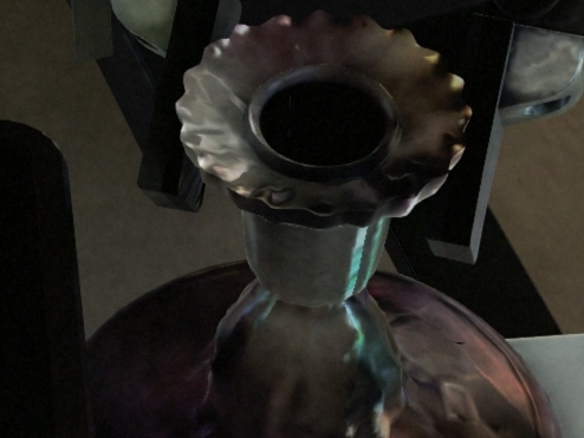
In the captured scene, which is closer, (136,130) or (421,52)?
(421,52)

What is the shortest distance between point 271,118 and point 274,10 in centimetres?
137.0

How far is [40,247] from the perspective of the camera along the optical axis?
421 millimetres

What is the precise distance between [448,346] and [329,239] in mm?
74

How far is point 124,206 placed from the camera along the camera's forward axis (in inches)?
78.63

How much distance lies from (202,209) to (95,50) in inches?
28.23

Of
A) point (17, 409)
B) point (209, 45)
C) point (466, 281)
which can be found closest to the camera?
point (209, 45)

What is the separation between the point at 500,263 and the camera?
179.9cm

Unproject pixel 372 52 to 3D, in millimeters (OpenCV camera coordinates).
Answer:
(13, -26, 406)

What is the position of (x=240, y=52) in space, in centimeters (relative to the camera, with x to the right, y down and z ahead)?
(-0.8, -2.6, 40.4)

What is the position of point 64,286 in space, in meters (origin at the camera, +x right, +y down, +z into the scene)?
(-0.037, 0.011, 0.415)

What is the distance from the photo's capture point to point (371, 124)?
1.321 ft

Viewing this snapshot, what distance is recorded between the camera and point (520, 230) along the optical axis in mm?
1987

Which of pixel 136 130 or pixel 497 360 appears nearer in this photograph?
pixel 497 360

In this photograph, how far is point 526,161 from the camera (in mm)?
2047

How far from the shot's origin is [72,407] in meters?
0.40

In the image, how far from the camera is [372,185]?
0.39 metres

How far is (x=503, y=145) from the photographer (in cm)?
206.0

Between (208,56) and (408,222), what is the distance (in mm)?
1427

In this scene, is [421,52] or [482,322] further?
[482,322]

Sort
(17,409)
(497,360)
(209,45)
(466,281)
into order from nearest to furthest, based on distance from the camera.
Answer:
1. (209,45)
2. (17,409)
3. (497,360)
4. (466,281)

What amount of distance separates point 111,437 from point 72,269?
0.04 m
